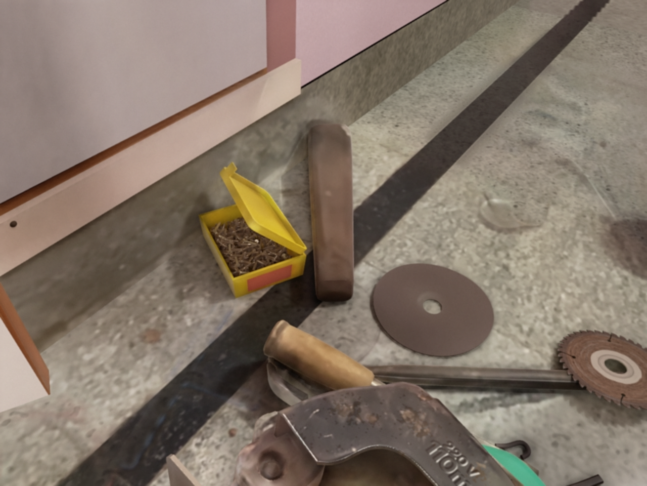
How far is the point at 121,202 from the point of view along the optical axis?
48.9 centimetres

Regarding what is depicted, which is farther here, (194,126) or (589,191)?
(589,191)

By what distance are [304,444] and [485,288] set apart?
403mm

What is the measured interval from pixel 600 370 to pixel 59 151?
1.665 ft

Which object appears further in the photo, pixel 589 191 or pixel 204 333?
pixel 589 191

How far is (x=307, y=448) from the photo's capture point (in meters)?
0.23

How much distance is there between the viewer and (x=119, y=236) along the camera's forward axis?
20.33 inches

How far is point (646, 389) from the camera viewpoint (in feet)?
1.58

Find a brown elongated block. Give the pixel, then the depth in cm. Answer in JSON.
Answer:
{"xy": [330, 257], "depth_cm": 55.0}

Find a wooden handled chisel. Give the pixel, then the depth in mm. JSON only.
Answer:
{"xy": [294, 353], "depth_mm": 444}

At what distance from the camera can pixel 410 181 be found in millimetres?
722

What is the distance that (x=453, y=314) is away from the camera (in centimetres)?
55.2

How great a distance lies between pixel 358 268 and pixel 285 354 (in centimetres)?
18.0

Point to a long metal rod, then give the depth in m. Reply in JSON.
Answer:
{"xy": [402, 370], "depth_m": 0.487}

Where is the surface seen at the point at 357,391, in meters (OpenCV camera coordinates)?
(0.016, 0.071, 0.254)

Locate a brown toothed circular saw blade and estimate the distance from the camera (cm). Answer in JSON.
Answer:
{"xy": [590, 357], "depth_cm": 51.2}

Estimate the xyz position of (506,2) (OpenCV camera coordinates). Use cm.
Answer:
(40.9, -53.8, 119.6)

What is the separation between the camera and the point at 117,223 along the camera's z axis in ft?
1.66

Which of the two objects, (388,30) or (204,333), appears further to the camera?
(388,30)

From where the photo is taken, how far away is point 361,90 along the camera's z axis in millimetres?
802

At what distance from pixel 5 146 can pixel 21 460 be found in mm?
246
